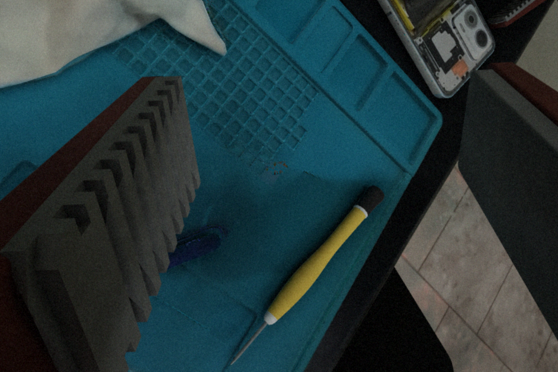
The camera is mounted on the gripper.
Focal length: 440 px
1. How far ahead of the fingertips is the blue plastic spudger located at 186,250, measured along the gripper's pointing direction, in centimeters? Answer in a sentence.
Measured along the approach axis, the fingertips are short of the blue plastic spudger located at 186,250 by 10.1 cm.
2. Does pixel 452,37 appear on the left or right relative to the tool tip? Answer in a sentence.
In the photo, pixel 452,37 is found to the right of the gripper.
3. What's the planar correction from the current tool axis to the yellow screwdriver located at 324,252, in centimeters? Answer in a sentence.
To line the gripper up with the yellow screwdriver located at 324,252 in its own frame, it should move 0.7 cm to the right and 14.1 cm down.
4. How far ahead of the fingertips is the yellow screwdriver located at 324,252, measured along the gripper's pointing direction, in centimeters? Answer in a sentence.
The approach-axis offset between the TCP and the yellow screwdriver located at 324,252 is 12.6 cm.
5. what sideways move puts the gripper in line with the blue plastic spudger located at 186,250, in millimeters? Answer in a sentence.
Measured sideways from the fingers, the position of the blue plastic spudger located at 186,250 is 63 mm to the left.
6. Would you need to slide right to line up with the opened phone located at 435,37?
Yes.
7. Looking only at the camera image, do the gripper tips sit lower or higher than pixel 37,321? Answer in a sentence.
In the camera image, the gripper tips appear higher than pixel 37,321.
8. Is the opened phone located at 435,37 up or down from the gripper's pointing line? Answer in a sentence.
For pointing at the opened phone located at 435,37, the required vertical shift in the gripper's frame is down.
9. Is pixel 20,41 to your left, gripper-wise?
Yes.
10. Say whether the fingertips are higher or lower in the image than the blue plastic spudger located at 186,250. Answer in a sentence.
In the image, the fingertips appear higher than the blue plastic spudger located at 186,250.
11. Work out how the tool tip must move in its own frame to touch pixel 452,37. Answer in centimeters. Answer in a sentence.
Measured from the fingertips in gripper coordinates, pixel 452,37 lies 10.1 cm to the right, 4.9 cm down and 24.9 cm forward.
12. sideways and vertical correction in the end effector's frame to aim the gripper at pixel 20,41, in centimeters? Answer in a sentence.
Aligning the claw with pixel 20,41 in the gripper frame takes 12.3 cm to the left and 1.7 cm down.
